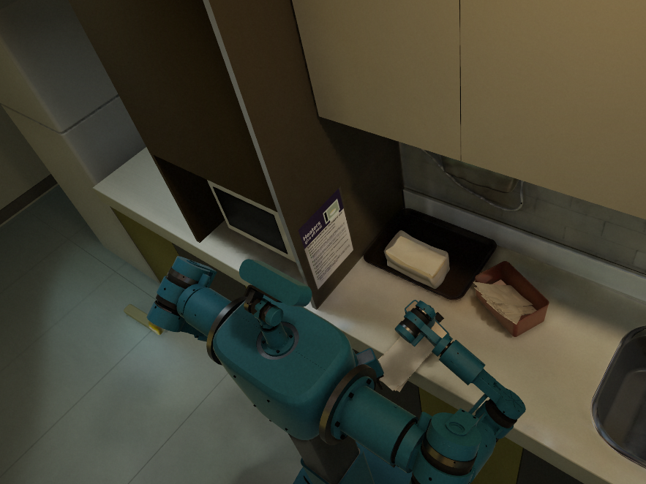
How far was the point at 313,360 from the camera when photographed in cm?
109.4

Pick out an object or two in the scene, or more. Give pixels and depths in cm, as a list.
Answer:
- reddish-brown box (529, 291): 172.9 cm
- translucent plastic packaging (407, 272): 191.1 cm

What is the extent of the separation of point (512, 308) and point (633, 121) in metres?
0.83

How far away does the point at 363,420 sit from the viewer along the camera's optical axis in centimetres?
105.5

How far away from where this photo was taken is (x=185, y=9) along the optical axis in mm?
1191

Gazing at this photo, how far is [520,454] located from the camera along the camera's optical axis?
65.42 inches

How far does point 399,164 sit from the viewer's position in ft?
6.59

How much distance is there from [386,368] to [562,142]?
91.4 centimetres

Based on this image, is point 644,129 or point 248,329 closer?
point 644,129

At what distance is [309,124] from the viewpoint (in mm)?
1510

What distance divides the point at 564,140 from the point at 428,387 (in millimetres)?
926

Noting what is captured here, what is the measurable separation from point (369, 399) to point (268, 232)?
1.05 m

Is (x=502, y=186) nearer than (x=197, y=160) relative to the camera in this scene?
Yes

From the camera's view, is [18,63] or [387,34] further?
[18,63]

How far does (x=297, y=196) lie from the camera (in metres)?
1.59

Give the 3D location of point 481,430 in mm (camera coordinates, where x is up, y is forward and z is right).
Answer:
(-418, 1209, 351)

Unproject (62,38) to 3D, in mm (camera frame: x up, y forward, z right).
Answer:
(887, 2357, -1133)

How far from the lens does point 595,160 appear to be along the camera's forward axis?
104.7cm
